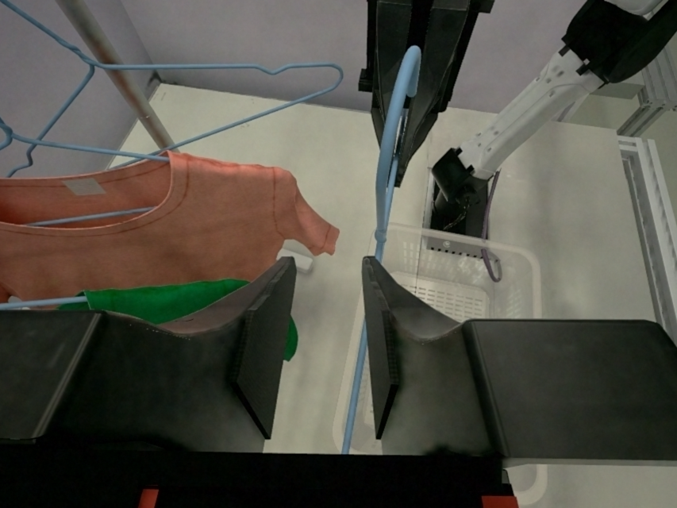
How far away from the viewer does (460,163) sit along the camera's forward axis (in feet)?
1.875

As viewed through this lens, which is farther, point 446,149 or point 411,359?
point 446,149

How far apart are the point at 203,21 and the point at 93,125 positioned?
339 mm

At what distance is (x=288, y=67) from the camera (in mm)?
347

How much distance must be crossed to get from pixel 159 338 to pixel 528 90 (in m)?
0.587

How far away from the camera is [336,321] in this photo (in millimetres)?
625

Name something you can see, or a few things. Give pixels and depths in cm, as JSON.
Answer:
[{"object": "blue hanger", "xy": [47, 301], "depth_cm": 24.1}, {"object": "plastic basket", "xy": [519, 266], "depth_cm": 56.6}]

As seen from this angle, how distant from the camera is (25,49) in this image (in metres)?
0.595

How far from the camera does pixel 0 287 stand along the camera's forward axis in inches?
16.99

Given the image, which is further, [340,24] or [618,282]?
[340,24]

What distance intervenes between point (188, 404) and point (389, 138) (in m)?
0.085

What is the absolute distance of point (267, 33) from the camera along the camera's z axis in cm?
77.8

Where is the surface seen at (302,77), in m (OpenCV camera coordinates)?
(-0.090, -0.441, 0.862)

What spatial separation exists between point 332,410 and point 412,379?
552 millimetres

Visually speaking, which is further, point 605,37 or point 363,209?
point 363,209

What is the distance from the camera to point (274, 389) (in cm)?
11.9

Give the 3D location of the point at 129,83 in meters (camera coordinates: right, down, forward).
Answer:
(-0.213, -0.174, 0.353)

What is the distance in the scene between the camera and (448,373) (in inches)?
1.59
